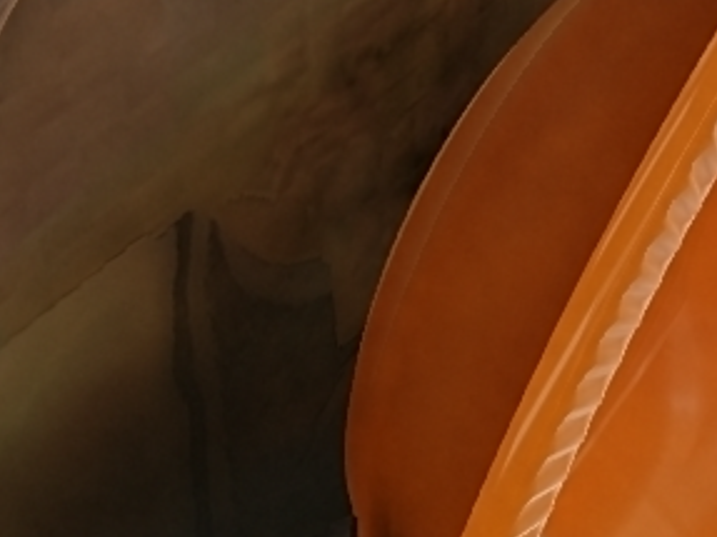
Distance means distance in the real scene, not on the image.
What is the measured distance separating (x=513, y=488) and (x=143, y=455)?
9.9 cm

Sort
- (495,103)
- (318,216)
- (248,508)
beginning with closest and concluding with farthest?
(495,103)
(318,216)
(248,508)

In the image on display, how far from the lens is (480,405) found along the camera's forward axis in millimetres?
115

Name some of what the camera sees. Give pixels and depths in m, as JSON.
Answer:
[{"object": "orange bowl", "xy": [580, 253], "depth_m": 0.109}]

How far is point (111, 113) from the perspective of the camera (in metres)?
0.15

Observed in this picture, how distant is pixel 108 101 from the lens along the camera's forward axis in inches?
5.85

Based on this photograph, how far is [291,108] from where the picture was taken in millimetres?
170

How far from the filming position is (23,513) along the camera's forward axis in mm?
171

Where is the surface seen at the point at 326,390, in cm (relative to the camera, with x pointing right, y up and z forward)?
(-0.5, -1.9, 20.7)

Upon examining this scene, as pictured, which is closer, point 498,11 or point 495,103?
point 495,103

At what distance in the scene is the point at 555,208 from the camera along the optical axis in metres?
0.12

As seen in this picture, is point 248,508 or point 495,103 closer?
point 495,103

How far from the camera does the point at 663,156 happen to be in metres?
0.09

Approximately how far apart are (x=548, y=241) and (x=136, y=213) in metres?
0.06

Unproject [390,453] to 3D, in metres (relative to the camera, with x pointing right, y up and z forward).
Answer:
(0.003, -0.018, 0.134)

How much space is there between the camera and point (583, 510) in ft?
0.71

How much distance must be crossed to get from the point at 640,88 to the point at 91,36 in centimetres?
6.0
